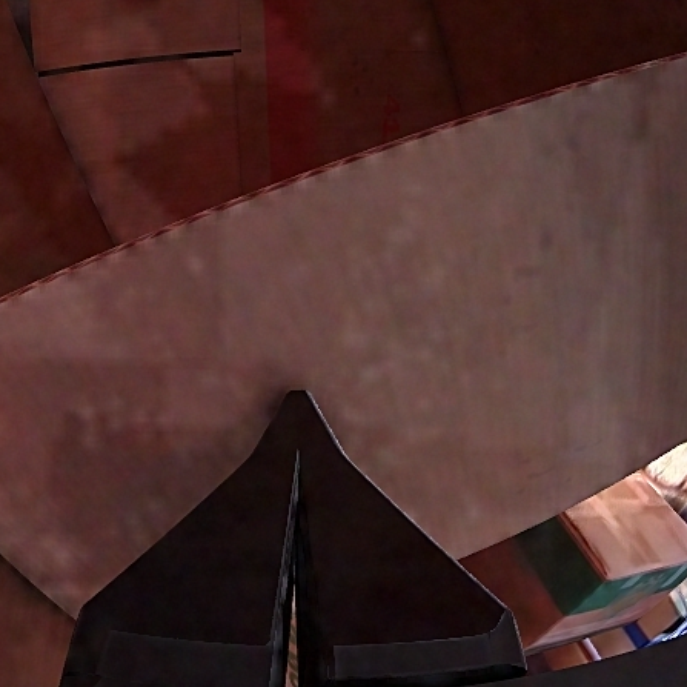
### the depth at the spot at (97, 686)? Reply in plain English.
Close to 36 mm.

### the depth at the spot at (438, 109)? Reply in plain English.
Close to 348 mm.

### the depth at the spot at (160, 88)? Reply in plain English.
Close to 298 mm.

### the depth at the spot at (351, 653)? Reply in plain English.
Close to 42 mm.

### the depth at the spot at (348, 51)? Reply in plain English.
Close to 313 mm.

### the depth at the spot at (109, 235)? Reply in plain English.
Close to 341 mm.

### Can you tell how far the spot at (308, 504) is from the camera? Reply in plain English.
I'd say 68 mm.

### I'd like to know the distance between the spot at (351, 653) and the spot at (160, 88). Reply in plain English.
About 340 mm, straight-line.

